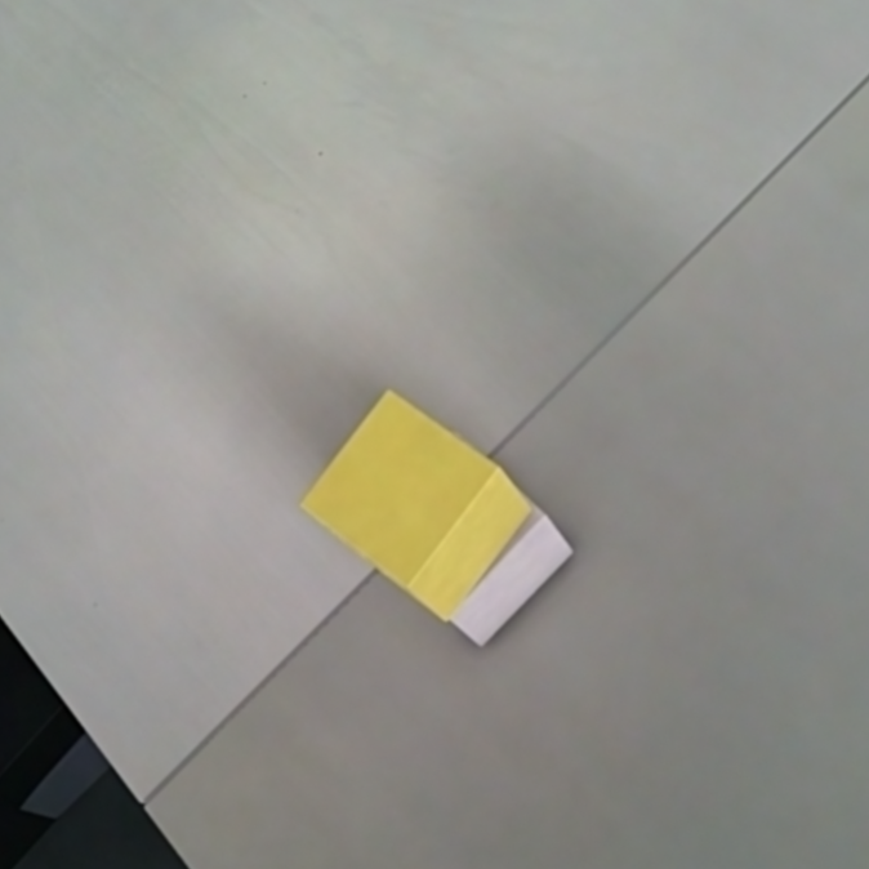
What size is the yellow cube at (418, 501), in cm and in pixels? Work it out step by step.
True size ≈ 8.2 cm
Opposite edges: (344, 444), (493, 560)
Size in the image = √((493 − 344)² + (560 − 444)²) = 189 px
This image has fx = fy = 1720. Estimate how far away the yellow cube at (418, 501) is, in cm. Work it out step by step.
Distance from the camera = focal length × true size / size in the image = 1720 × 8.2 / 189 = 74.6 cm
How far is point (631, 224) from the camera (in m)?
0.834
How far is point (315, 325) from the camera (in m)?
0.866
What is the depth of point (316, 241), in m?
0.885
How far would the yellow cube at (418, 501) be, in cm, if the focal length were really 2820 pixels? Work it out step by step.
Distance from the camera = focal length × true size / size in the image = 2820 × 8.2 / 189 = 122.3 cm
